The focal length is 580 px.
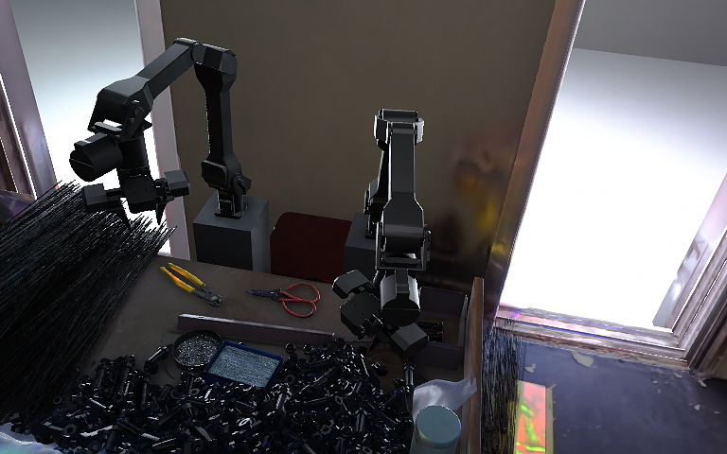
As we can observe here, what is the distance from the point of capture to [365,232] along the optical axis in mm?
1345

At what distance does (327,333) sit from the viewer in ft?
3.470

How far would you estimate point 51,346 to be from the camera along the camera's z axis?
0.977 m

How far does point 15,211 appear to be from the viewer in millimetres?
1808

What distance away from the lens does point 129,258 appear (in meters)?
1.210

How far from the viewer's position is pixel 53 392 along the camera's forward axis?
91.7 cm

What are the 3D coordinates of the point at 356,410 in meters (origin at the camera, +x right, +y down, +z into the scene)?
(-0.011, 0.282, 0.892)

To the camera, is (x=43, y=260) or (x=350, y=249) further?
(x=350, y=249)

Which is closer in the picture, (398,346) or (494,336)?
(398,346)

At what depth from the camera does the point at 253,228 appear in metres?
1.345

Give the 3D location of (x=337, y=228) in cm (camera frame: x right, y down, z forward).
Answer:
(-8.5, 0.5, 187.9)

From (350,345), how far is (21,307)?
559 mm

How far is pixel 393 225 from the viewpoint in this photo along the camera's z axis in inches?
33.91

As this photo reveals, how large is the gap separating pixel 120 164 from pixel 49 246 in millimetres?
255

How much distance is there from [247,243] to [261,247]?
3.82 inches

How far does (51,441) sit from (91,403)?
0.264ft

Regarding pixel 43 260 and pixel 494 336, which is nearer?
pixel 43 260

